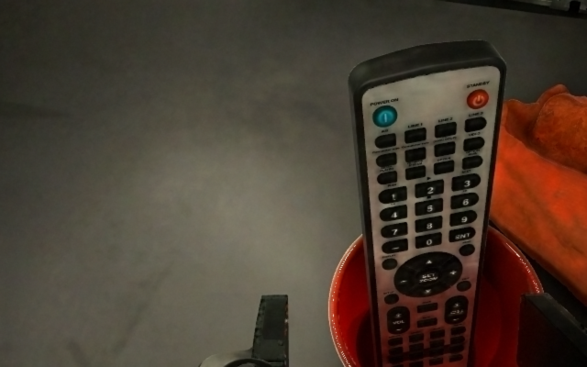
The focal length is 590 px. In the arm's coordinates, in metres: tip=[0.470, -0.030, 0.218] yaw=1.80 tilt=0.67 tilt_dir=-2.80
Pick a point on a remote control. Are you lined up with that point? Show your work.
Remote control: at (418, 307)
Where the gripper would land if lowered straight down: below the picture
Offset right in the picture ≈ 0.018 m
Offset up in the picture ≈ 0.026 m
Picture right, in the arm's axes = (cos(yaw), sin(yaw)) = (cos(1.80), sin(1.80)) = (-0.227, 0.974)
Picture up, in the arm's axes = (-sin(yaw), cos(yaw)) = (-0.974, -0.227)
Move = offset right × picture right + offset up × picture up = 0.018 × (-0.227, 0.974) + 0.026 × (-0.974, -0.227) = (-0.029, 0.012) m
New position = tip + move = (0.470, -0.030) + (-0.029, 0.012) = (0.441, -0.018) m
Length of the move = √((-0.029)² + 0.012²) = 0.031 m
Lined up (within 0.02 m)? 0.031 ≥ 0.02, so no
